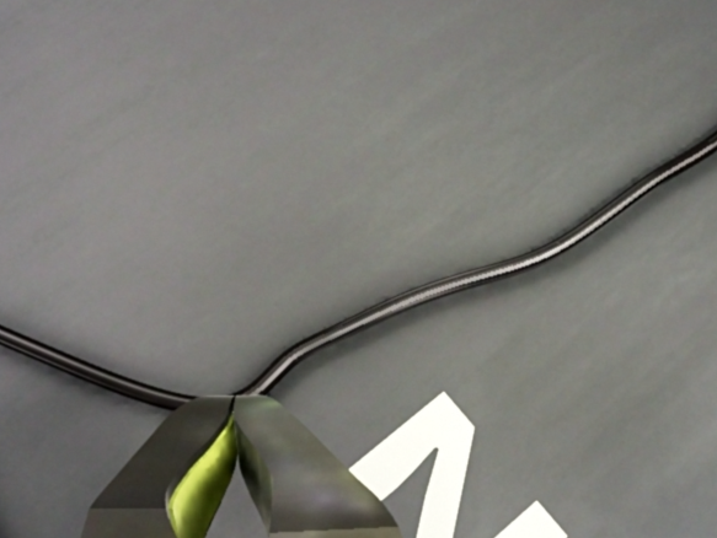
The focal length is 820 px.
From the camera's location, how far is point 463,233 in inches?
8.17

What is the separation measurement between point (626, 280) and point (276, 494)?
5.42 inches

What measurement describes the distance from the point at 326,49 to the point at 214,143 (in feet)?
0.136

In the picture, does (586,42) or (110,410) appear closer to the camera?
(110,410)

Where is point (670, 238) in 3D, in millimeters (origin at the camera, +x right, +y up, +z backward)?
(79, 8, -208)

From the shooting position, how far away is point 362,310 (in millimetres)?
200

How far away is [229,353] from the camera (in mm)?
195

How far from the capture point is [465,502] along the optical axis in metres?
0.184

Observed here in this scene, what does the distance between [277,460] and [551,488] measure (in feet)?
0.341

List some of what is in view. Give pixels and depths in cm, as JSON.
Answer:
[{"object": "black cable", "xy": [665, 173], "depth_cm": 20.9}]

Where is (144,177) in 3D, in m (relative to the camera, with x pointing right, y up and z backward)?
(-0.055, 0.024, -0.211)

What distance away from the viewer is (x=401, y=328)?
19.8 centimetres

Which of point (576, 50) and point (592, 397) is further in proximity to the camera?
point (576, 50)

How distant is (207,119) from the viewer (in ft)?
0.714

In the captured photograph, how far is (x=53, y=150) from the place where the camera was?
21.4cm

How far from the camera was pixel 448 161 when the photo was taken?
0.215 meters

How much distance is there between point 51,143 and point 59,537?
0.100 metres
